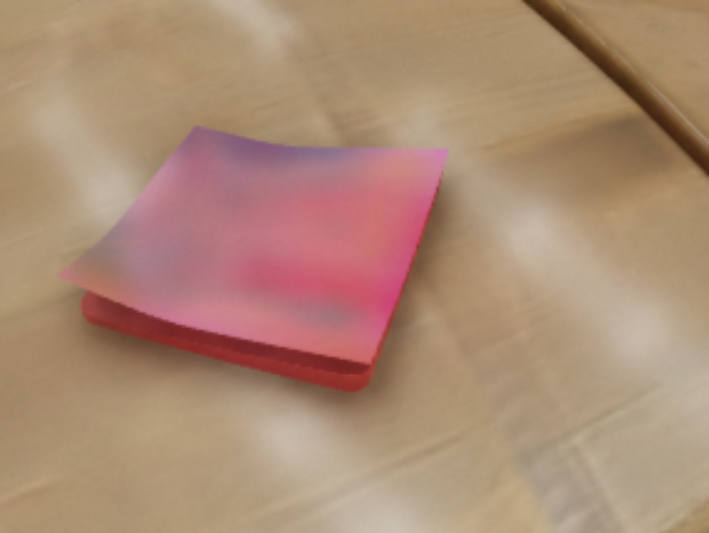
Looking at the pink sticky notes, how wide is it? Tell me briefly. Probably around 6.3cm.
